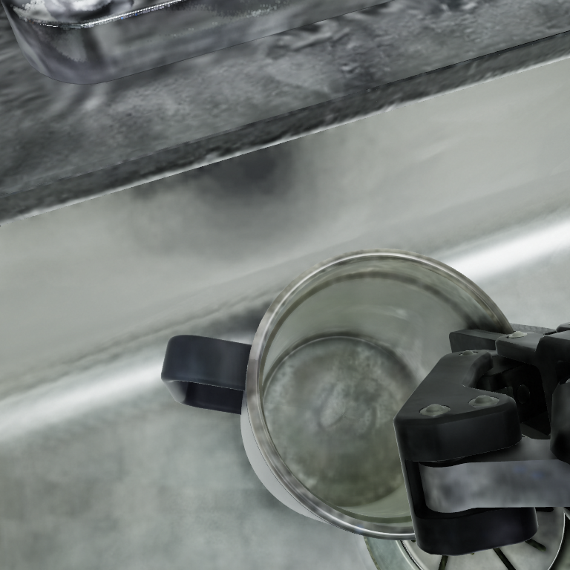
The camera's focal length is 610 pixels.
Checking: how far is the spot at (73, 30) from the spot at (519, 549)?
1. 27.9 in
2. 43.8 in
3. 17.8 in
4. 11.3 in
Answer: 4
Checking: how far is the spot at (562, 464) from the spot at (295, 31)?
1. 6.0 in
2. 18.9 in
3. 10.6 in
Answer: 1
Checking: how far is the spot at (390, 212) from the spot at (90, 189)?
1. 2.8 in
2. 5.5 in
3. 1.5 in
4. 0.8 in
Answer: 2
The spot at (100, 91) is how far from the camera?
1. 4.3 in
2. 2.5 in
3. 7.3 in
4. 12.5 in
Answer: 3
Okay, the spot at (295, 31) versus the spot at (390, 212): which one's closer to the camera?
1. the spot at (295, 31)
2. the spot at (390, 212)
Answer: 1
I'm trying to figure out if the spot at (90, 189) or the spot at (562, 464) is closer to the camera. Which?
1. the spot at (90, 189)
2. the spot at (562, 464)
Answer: 2
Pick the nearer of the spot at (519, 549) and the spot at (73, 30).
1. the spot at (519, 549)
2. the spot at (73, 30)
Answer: 2
